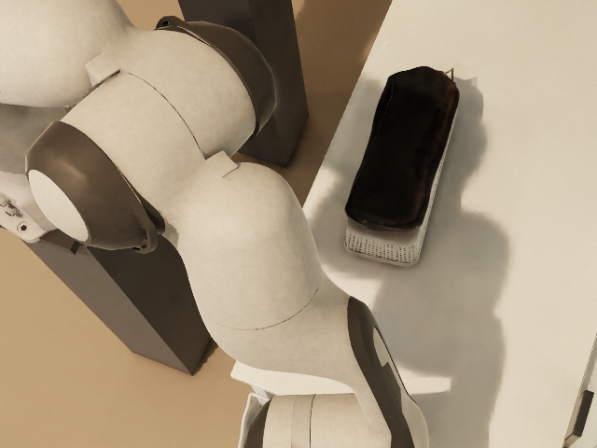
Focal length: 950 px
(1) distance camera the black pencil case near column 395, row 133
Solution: 1.15 m
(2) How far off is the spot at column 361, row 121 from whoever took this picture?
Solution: 1.28 m
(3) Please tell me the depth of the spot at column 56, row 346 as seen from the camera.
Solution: 2.00 m
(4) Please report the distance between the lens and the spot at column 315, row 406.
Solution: 0.96 m
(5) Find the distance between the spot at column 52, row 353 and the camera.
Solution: 1.99 m
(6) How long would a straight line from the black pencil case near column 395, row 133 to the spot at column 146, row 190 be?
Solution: 0.51 m
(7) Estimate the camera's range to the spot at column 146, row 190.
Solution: 0.70 m
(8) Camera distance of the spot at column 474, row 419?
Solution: 1.12 m
